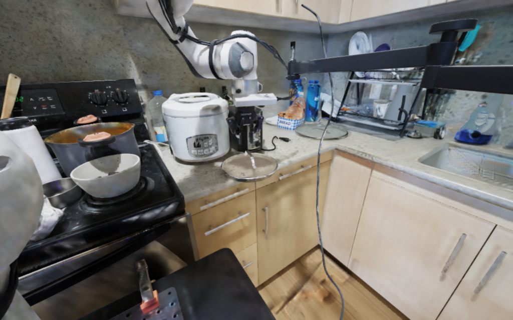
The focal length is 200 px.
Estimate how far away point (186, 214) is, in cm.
55.4
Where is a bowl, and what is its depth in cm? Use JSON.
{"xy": [110, 184], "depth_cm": 49.4}
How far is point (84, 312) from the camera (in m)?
0.480
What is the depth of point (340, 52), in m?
1.505
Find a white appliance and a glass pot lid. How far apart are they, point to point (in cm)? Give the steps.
White appliance: at (202, 121), depth ≈ 74.8 cm
Glass pot lid: at (247, 163), depth ≈ 76.2 cm
Difference in the image plane ≈ 23.2 cm
Depth difference = 76.2 - 74.8 = 1.4 cm
Total distance = √(difference in the image plane² + depth difference²) = √(23.2² + 1.4²) = 23.2 cm
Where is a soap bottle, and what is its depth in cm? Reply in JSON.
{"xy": [491, 110], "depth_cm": 92.0}
